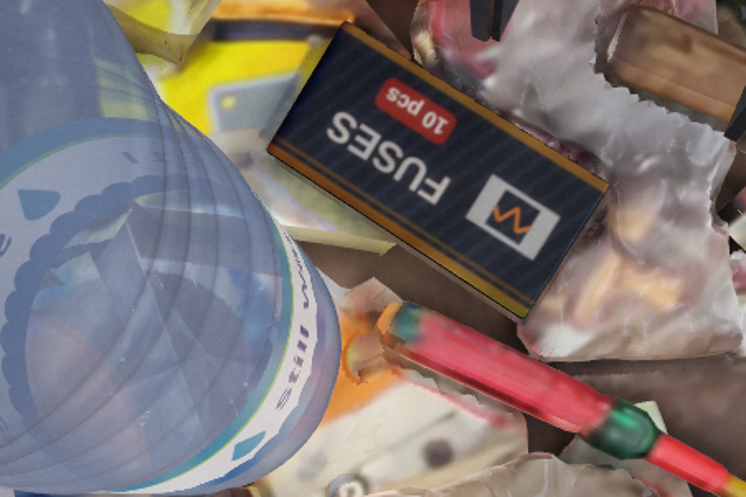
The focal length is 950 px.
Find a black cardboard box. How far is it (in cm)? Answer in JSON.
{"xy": [365, 149], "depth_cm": 29.5}
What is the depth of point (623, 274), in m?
0.30
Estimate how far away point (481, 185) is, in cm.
28.6
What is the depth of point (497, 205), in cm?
28.3
